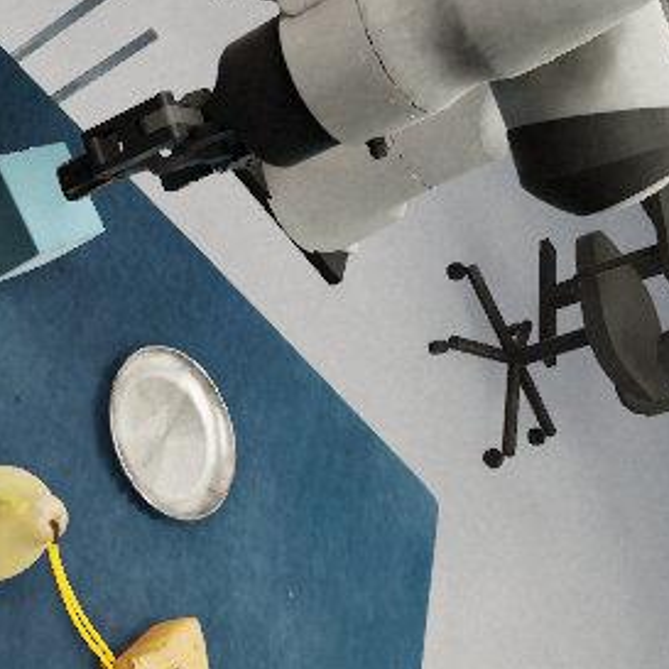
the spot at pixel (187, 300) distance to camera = 85 cm.
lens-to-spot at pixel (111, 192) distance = 81 cm.
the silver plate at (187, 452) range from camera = 79 cm.
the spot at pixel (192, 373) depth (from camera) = 81 cm.
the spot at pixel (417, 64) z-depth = 48 cm.
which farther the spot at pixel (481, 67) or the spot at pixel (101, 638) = The spot at pixel (101, 638).
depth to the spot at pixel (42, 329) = 71 cm.
